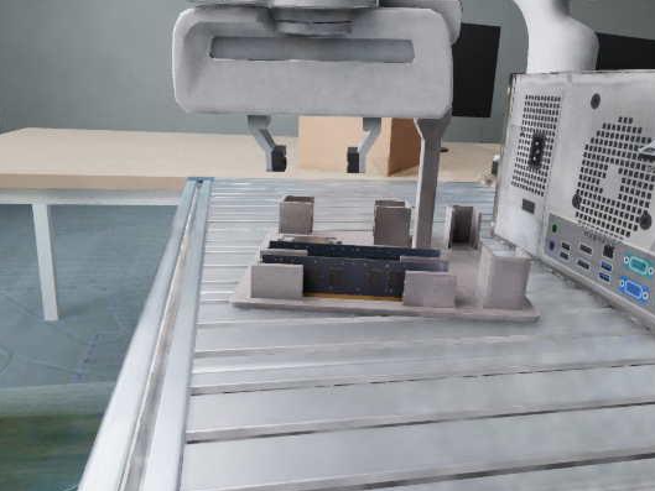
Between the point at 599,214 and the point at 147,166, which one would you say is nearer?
the point at 599,214

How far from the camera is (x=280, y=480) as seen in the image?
0.23 metres

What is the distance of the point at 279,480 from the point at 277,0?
28.2 cm

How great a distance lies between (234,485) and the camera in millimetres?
223

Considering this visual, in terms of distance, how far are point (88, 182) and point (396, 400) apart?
120.2 cm

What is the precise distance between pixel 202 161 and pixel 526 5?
38.46 inches

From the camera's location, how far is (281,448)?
9.68 inches

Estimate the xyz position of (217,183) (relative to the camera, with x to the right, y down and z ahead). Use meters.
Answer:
(-0.167, -0.094, 0.861)

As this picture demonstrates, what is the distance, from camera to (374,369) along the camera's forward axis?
317 mm

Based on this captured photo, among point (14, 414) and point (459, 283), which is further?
point (14, 414)

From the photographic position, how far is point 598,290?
430mm

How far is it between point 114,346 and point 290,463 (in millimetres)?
2149

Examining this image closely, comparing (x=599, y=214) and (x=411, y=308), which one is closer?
(x=411, y=308)

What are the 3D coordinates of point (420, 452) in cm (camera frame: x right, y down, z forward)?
(4.1, 9.1, 24.6)

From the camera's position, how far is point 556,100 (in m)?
0.49

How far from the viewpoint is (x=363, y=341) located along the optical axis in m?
0.35

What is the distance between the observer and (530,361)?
0.33 metres
